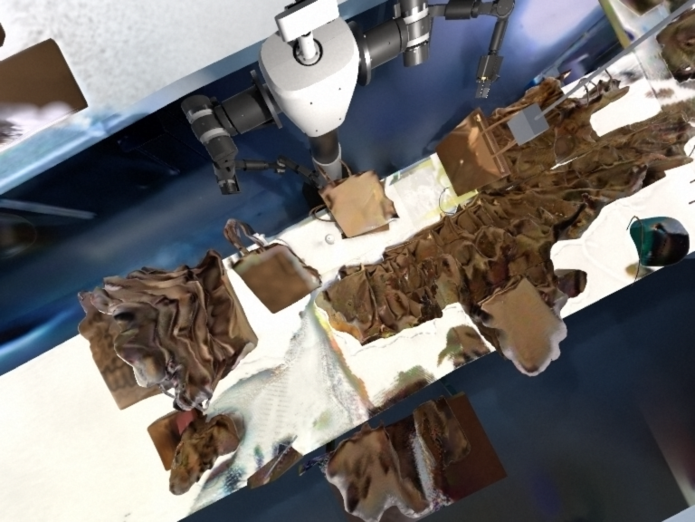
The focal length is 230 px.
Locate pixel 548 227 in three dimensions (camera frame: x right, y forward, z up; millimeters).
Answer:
(1073, 1221, 181)

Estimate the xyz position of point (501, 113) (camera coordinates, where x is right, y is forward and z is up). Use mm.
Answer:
(806, 1196, 768)

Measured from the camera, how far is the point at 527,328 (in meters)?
1.216

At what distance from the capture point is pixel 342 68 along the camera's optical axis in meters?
0.699

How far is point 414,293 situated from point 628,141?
4.513ft

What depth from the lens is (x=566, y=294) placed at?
1.227 m

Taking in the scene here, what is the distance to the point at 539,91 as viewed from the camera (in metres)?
1.230

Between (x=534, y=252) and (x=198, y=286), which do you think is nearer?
(x=198, y=286)

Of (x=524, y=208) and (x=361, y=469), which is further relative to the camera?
(x=361, y=469)

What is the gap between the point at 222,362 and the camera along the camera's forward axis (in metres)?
1.150

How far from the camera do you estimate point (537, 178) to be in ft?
4.074

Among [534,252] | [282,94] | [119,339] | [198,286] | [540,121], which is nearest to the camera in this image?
[540,121]

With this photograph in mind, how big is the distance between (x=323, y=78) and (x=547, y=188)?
129.6 centimetres

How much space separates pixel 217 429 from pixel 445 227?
1683mm

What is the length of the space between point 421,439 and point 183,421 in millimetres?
1367

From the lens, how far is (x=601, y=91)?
126.6cm

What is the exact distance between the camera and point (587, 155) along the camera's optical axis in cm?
122.8

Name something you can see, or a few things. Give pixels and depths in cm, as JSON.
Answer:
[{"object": "brown bag", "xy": [474, 158], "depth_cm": 123.5}]
